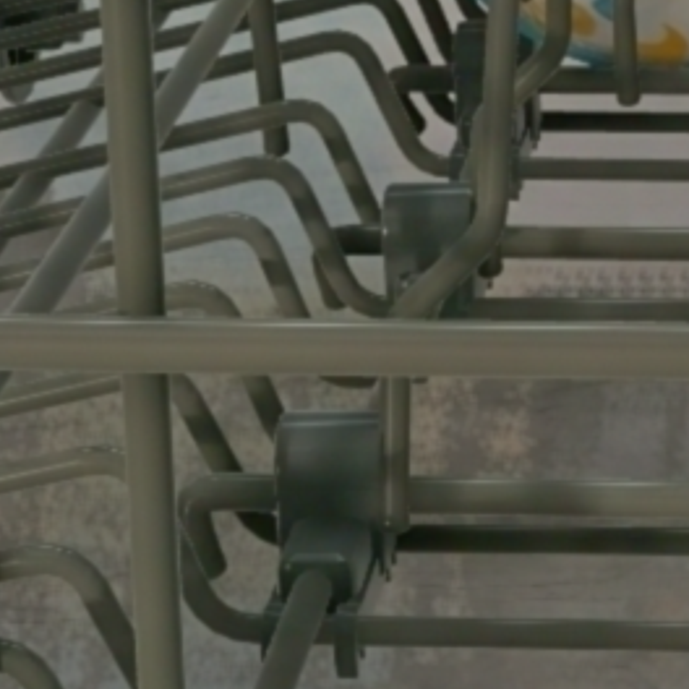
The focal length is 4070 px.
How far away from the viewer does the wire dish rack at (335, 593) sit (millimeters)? 463
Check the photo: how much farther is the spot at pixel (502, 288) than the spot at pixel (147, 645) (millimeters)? 319
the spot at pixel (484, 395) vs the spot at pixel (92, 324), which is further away spot at pixel (484, 395)
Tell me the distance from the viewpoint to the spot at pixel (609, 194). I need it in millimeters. 741
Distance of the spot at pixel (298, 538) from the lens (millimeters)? 469
